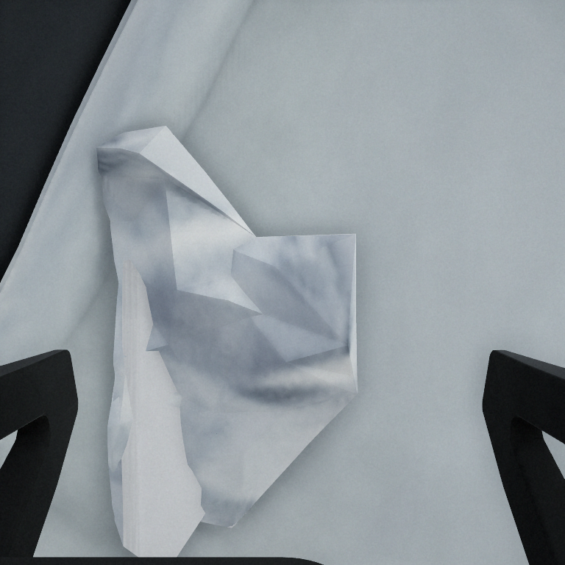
**Along the viewing direction, how far away is pixel [118, 432]? Report lengths in inches. Roughly is fine.**
6 in.

**How far from the camera would you say the crumpled white sheet seen at [210, 317] is? Report lengths in inches. Roughly is fine.**
5 in.

**Where along the depth axis is pixel [115, 98], counting from the camera? Report lengths in inches. Roughly is fine.**
5 in.

